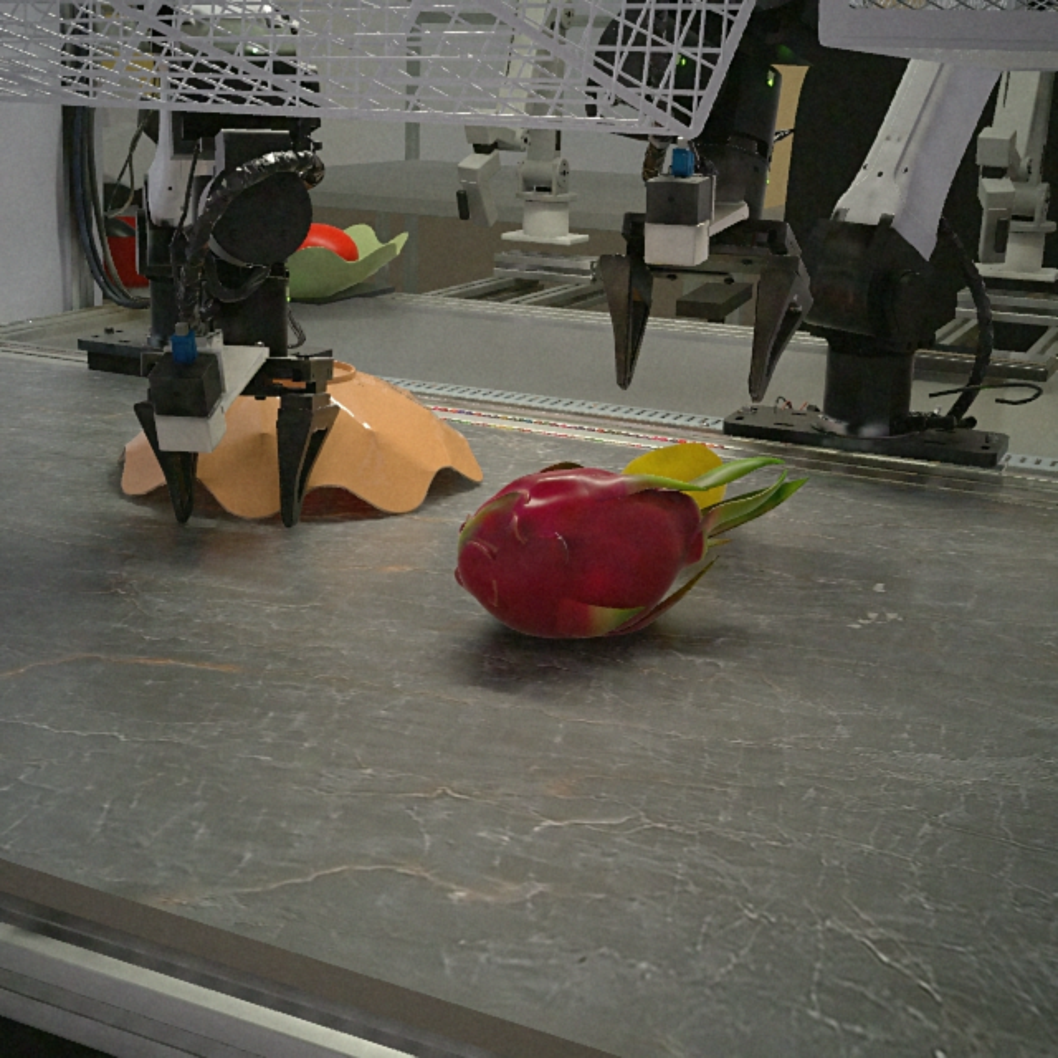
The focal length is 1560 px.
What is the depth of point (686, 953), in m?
0.509
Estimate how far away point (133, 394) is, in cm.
129.8
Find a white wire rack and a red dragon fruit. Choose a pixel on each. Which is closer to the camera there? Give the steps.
White wire rack: pixel (199, 42), depth ≈ 44.2 cm
Red dragon fruit: pixel (554, 581), depth ≈ 74.7 cm
Compare the depths: 44.2 < 74.7
Closer to the camera: white wire rack
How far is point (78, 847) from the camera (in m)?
0.560
